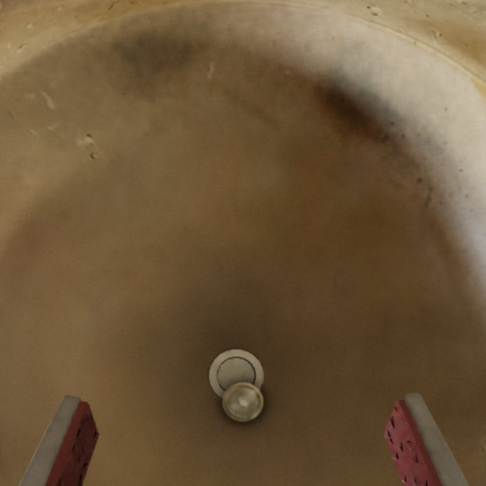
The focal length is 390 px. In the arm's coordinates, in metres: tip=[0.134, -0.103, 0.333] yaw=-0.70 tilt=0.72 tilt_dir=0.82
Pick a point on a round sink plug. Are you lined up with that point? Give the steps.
Round sink plug: at (244, 398)
Spot straight below the gripper: (225, 380)
Offset right in the picture ≈ 0.016 m
Offset up in the picture ≈ -0.016 m
Picture right, in the arm's axes = (cos(yaw), sin(yaw)) = (cos(-0.70), sin(-0.70)) = (0.765, -0.644)
Picture up, in the arm's axes = (-sin(yaw), cos(yaw)) = (0.644, 0.765)
Move = offset right × picture right + offset up × picture up = 0.016 × (0.765, -0.644) + (-0.016) × (0.644, 0.765) = (0.002, -0.023) m
Goal = tip + move = (0.134, -0.103) + (0.002, -0.023) = (0.136, -0.126) m
Length of the move = √(0.002² + (-0.023)²) = 0.023 m
Lined up (within 0.02 m)? 0.023 ≥ 0.02, so no
